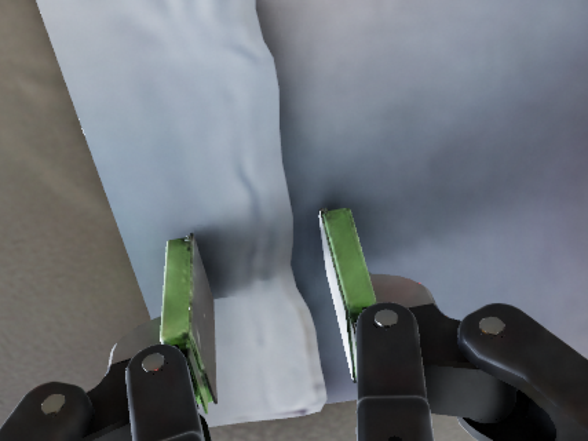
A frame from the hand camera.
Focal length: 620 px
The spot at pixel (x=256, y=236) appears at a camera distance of 16 cm.
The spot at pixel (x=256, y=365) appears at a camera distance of 19 cm.
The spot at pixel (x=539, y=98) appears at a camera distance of 15 cm.
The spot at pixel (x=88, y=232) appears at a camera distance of 16 cm.
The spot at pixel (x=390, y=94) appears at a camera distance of 14 cm.
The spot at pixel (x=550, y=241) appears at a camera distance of 18 cm.
